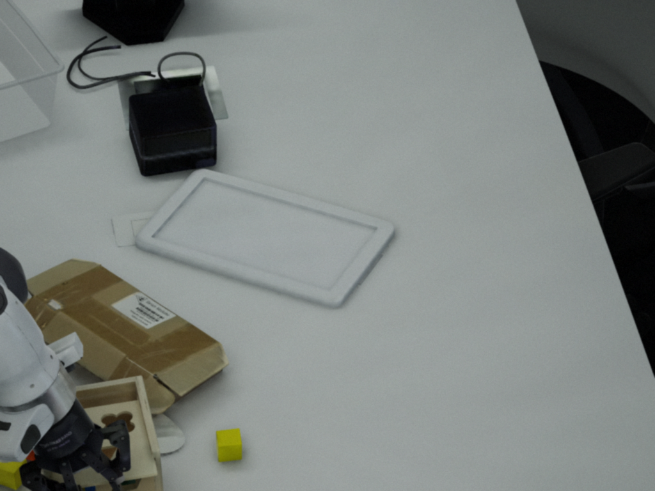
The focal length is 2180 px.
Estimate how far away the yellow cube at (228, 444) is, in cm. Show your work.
Real size: about 4.0 cm
Edge pixels: (227, 429), (230, 460)
Apparent size = sqrt((230 - 227)^2 + (460 - 429)^2) = 31 px
Depth = focal length * real size / apparent size = 2180 * 4.0 / 31 = 281.3 cm
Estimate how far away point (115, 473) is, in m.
2.544
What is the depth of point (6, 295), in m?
2.359
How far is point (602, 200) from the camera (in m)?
3.367
